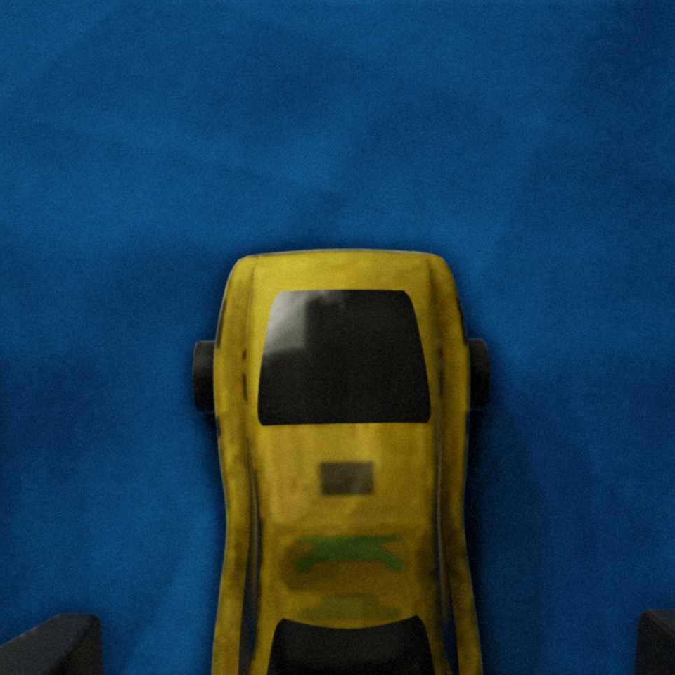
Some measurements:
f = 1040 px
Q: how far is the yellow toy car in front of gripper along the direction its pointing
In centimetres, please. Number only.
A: 1.9
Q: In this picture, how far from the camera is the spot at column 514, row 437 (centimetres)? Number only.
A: 14.1
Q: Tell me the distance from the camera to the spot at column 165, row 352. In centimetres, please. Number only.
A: 14.2
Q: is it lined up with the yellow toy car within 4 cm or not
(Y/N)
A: Y
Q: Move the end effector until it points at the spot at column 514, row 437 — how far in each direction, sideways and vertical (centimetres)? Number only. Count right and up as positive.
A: 2.2, 1.3
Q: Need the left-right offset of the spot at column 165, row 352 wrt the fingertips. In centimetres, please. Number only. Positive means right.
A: -2.6
